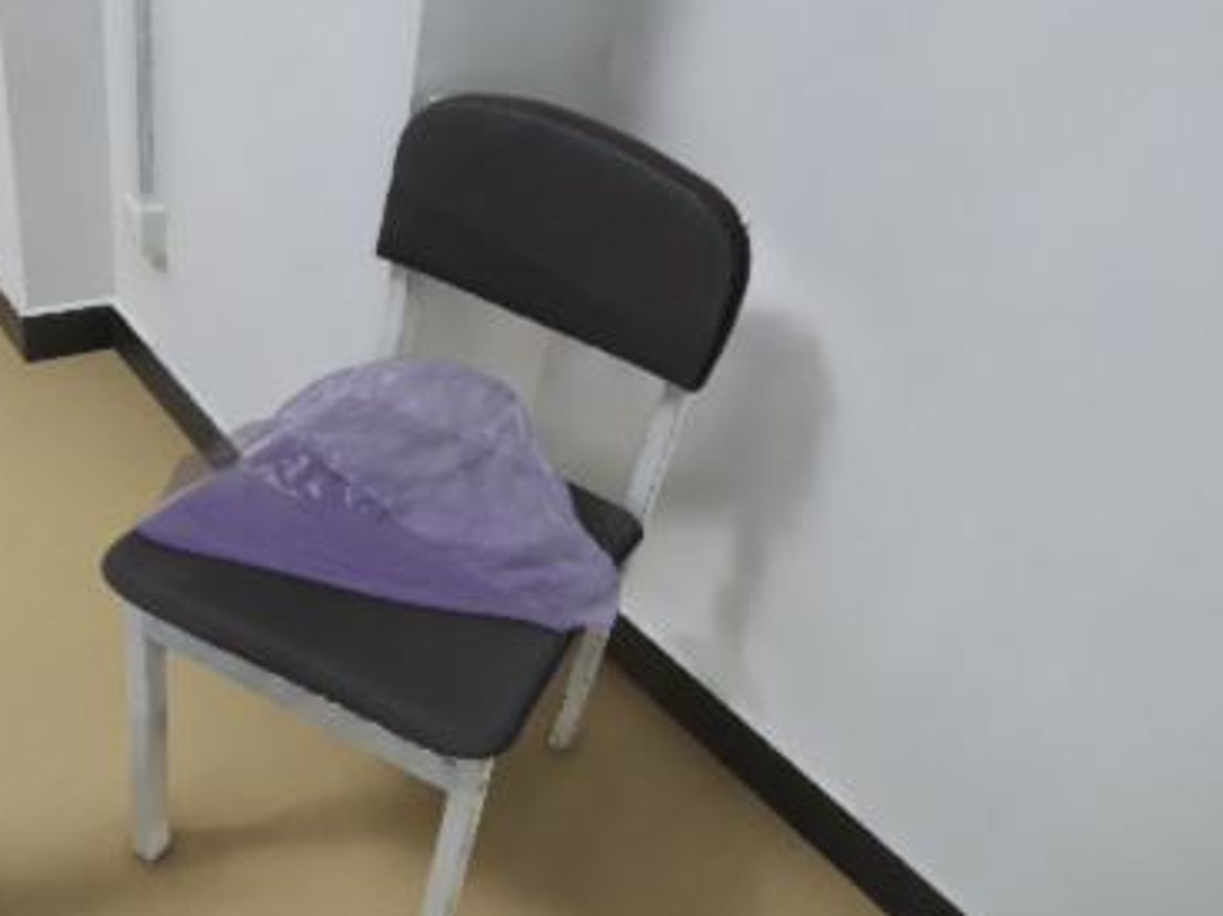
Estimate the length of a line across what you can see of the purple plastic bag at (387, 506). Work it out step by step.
True size ≈ 23.4 cm
Endpoints: (368, 595), (421, 356)
Size in the image = sqrt((421 - 368)^2 + (595 - 356)^2) = 245 px
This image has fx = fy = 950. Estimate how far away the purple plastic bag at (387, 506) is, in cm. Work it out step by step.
Depth = focal length * true size / size in the image = 950 * 23.4 / 245 = 90.7 cm
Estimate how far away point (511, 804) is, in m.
1.19
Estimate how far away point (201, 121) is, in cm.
132.3
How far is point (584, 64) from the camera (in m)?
1.13
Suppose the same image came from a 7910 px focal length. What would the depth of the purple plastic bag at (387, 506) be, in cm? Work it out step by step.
Depth = focal length * true size / size in the image = 7910 * 23.4 / 245 = 755.5 cm
